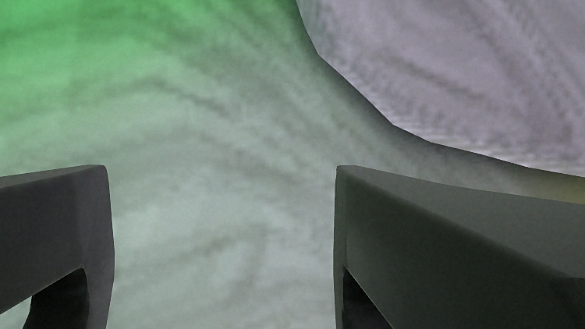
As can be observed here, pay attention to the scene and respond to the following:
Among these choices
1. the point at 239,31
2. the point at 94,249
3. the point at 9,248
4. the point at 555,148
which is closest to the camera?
the point at 9,248

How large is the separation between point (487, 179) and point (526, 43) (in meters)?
0.039

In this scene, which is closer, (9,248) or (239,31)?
(9,248)

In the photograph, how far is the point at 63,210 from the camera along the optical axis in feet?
0.276

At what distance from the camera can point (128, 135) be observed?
187 millimetres

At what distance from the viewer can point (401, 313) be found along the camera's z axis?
0.060m

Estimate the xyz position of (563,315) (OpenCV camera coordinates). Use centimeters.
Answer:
(0.9, 0.5, 3.1)

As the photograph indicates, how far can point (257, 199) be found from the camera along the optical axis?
19.5cm

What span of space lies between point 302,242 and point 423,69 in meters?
0.046

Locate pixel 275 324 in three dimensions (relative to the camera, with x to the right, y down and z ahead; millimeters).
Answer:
(-4, 34, 189)

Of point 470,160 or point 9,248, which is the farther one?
point 470,160

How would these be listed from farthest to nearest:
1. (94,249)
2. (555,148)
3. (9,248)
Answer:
(555,148), (94,249), (9,248)

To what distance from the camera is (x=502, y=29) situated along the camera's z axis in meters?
0.171

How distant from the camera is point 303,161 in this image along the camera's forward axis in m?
0.199

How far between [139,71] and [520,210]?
0.477ft

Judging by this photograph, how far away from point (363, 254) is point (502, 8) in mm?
103

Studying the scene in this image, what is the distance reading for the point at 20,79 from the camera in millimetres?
177

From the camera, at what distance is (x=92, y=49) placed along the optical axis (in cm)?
18.4

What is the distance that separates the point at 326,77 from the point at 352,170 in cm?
10.8

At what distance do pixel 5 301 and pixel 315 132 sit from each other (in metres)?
0.135

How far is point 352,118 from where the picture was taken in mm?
200

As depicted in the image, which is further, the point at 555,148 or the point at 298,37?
the point at 298,37

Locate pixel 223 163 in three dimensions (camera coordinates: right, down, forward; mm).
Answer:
(-15, 0, 194)
